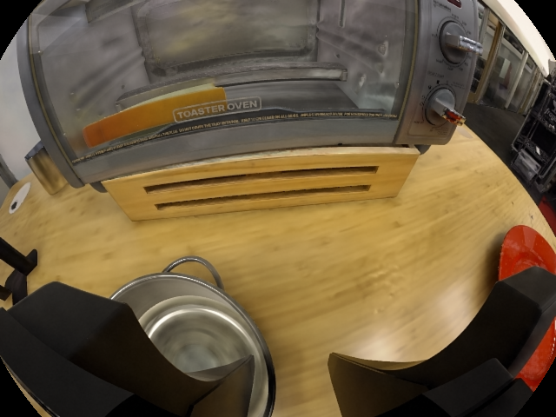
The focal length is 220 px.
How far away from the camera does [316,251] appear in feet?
0.61

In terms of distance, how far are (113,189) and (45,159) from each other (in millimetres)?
224

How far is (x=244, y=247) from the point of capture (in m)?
0.19

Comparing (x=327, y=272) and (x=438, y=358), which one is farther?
(x=327, y=272)

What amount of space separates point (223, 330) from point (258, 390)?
0.175 feet

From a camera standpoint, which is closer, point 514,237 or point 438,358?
point 438,358

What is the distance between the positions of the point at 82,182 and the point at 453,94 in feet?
1.12

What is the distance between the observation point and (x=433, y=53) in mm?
103

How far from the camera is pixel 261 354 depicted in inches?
5.16

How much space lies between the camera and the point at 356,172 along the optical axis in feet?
0.61

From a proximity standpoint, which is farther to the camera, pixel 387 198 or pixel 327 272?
pixel 387 198

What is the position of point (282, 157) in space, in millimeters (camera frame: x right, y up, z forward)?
(4, 39, 163)

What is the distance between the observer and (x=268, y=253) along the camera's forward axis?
185 mm

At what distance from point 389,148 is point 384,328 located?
15.4 centimetres

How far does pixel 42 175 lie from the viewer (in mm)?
199

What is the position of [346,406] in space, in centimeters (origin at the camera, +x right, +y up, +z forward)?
(3.2, -9.2, 6.7)

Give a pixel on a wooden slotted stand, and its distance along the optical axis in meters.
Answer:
(376, 183), 0.199 meters

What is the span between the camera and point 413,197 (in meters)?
0.22
